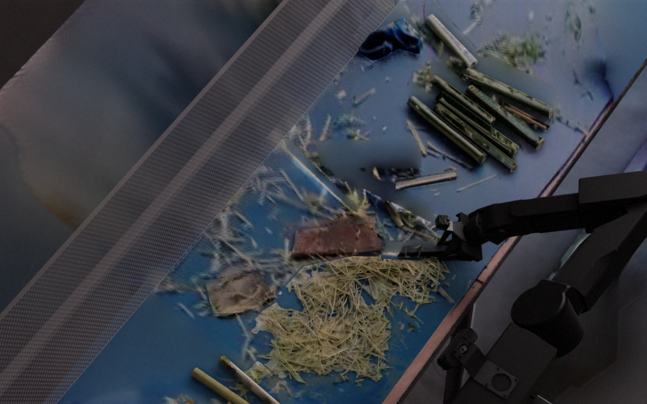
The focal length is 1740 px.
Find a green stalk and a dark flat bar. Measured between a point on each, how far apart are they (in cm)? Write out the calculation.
Green stalk: pixel (474, 107), depth ≈ 411.3 cm
Dark flat bar: pixel (405, 249), depth ≈ 392.3 cm
Offset in the image plane ≈ 37.2 cm
Depth offset = 411.3 − 392.3 = 19.0 cm
Total distance = √(offset in the image plane² + depth offset²) = √(37.2² + 19.0²) = 41.8 cm
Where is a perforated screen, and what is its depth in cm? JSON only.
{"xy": [97, 290], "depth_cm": 361.7}
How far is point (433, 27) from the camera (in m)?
4.247
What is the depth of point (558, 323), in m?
3.509
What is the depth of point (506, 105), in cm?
413.1
